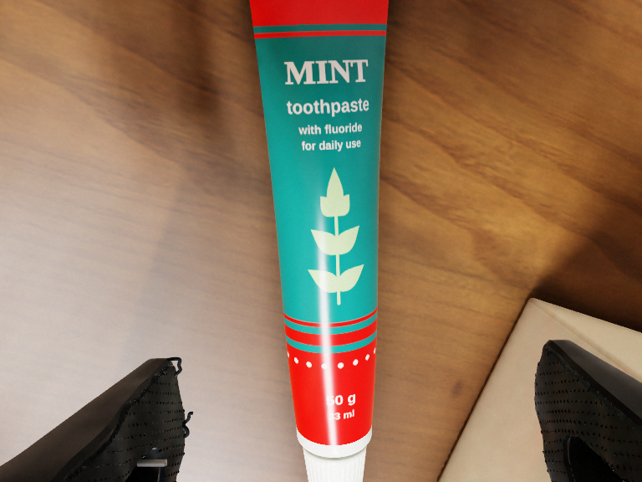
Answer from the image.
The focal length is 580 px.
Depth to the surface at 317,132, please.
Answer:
approximately 13.0 centimeters
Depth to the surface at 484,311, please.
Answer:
approximately 17.5 centimeters
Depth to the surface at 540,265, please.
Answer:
approximately 17.4 centimeters
